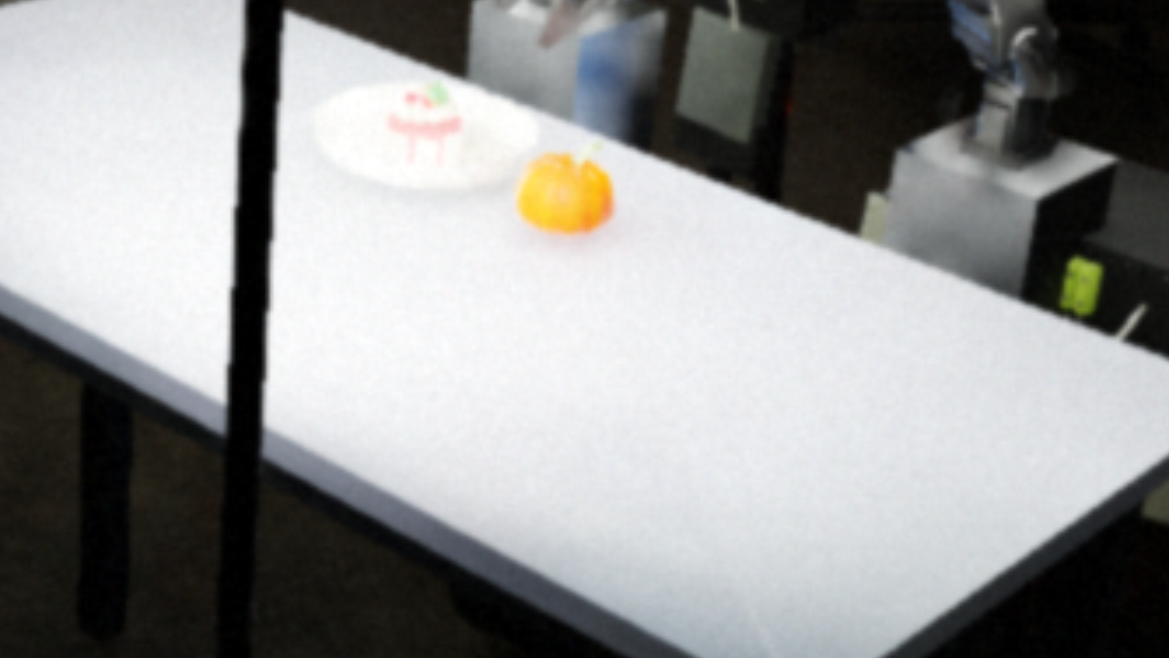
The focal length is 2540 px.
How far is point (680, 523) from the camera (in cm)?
164.4
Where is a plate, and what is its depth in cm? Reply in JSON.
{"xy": [512, 127], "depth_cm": 222.1}
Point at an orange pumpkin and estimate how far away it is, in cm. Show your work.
Location: (565, 204)
Endpoints: (514, 206), (612, 183)
Apparent size = √((612 - 514)² + (206 - 183)²) = 101 px
True size ≈ 8.0 cm
Distance = focal length · true size / apparent size = 2540 · 8.0 / 101 = 201.2 cm
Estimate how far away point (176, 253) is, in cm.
198.6
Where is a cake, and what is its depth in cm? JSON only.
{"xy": [418, 120], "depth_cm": 214.5}
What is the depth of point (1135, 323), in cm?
224.2
